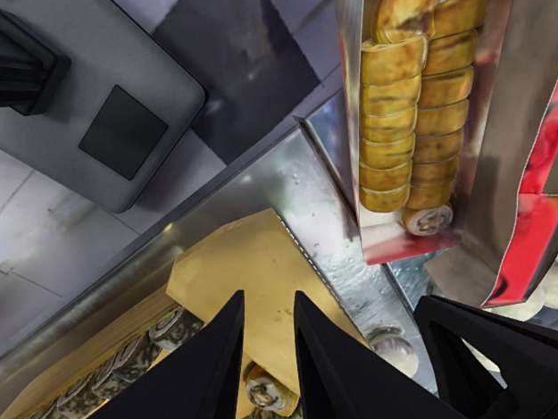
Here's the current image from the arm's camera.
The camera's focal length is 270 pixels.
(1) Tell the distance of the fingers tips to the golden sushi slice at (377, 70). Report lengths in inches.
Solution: Around 7.2 inches to the golden sushi slice at (377, 70).
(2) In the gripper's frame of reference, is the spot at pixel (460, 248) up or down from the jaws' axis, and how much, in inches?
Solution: The TCP, moving up or down in the gripper frame to center on the spot at pixel (460, 248), needs to go 2.2 inches down.
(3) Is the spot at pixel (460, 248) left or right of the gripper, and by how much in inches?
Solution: Approximately 7.4 inches to the right.
